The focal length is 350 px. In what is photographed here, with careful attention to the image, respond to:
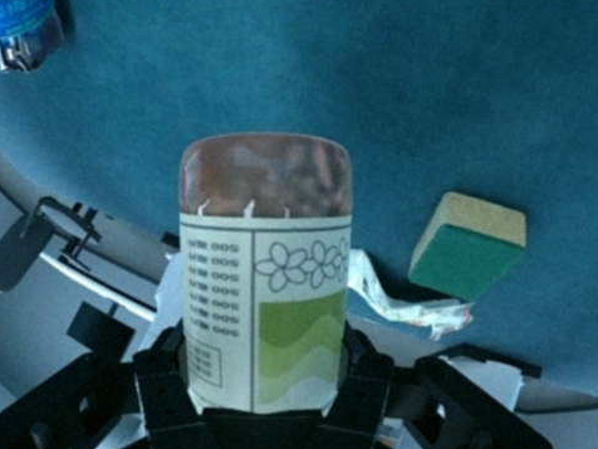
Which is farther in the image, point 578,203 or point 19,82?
point 19,82

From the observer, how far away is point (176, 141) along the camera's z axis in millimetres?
298

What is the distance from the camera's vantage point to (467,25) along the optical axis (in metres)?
0.131

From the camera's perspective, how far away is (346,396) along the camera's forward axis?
3.07 inches

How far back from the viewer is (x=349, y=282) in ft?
1.290

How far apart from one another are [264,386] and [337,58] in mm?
163

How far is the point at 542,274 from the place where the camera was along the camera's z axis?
0.872 feet

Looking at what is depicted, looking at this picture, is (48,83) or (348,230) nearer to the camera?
(348,230)

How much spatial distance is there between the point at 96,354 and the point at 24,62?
216mm

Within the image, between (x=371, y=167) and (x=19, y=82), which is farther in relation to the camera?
(x=19, y=82)

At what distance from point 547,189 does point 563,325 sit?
24.7cm

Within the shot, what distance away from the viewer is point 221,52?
0.195 metres

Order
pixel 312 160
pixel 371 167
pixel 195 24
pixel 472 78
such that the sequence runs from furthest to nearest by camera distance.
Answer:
1. pixel 371 167
2. pixel 195 24
3. pixel 472 78
4. pixel 312 160

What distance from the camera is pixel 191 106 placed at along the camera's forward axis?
24.9cm

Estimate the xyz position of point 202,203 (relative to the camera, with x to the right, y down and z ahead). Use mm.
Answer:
(-30, -7, 104)

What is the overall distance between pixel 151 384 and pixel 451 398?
8.1cm

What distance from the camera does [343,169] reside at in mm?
113

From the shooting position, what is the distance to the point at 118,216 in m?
0.560

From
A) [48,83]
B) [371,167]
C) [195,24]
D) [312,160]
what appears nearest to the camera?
[312,160]

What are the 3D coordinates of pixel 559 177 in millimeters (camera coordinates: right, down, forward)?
(166, -30, 178)

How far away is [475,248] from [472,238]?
0.013 meters

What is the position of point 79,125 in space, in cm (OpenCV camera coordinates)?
(-24.4, -11.5, 32.7)
